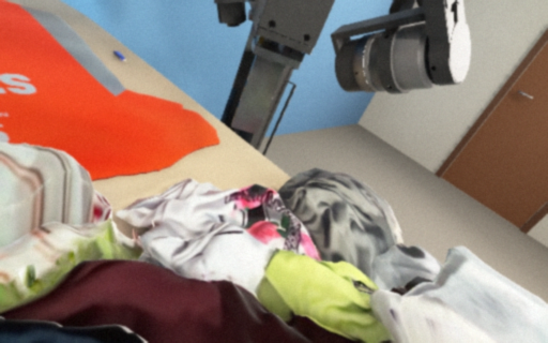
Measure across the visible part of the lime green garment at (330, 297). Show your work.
Physical size: about 5.5 cm
Opposite edges: (323, 325), (341, 261)
Size in the image = sqrt((341 - 323)^2 + (325 - 261)^2) = 66 px
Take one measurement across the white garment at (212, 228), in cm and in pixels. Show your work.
Physical size: about 19.4 cm
Opposite edges: (123, 209), (316, 250)
Size in the image = sqrt((316 - 123)^2 + (250 - 209)^2) = 197 px
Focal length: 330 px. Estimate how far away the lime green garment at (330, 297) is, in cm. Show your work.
Distance from the camera = focal length * physical size / size in the image = 330 * 5.5 / 66 = 27.5 cm
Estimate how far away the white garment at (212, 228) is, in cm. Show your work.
Distance from the camera = focal length * physical size / size in the image = 330 * 19.4 / 197 = 32.5 cm
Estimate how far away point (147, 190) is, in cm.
38.4
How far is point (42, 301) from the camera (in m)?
0.170
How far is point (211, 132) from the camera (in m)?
0.557
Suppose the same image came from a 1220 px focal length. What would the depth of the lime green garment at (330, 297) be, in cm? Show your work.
Distance from the camera = focal length * physical size / size in the image = 1220 * 5.5 / 66 = 101.7 cm
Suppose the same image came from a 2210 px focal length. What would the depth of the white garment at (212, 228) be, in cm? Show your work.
Distance from the camera = focal length * physical size / size in the image = 2210 * 19.4 / 197 = 217.6 cm
